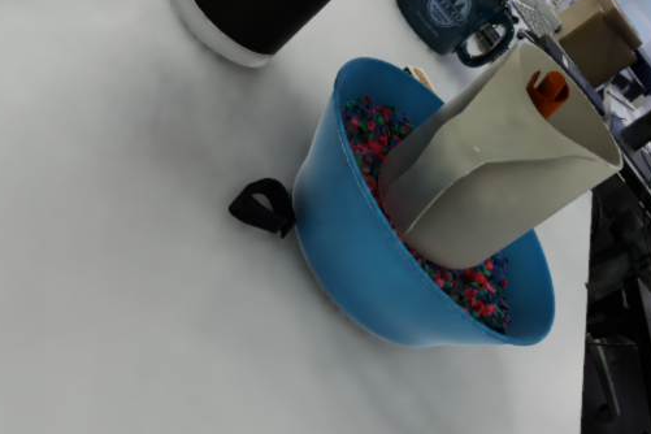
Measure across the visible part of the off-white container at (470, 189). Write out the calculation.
Actual span ~ 12.6 cm
Edge pixels: (408, 244), (583, 93)
Span in pixels = sqrt((583 - 408)**2 + (244 - 93)**2) = 231 px
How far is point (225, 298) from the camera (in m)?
0.258
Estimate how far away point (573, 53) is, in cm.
164.5
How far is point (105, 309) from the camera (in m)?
0.213
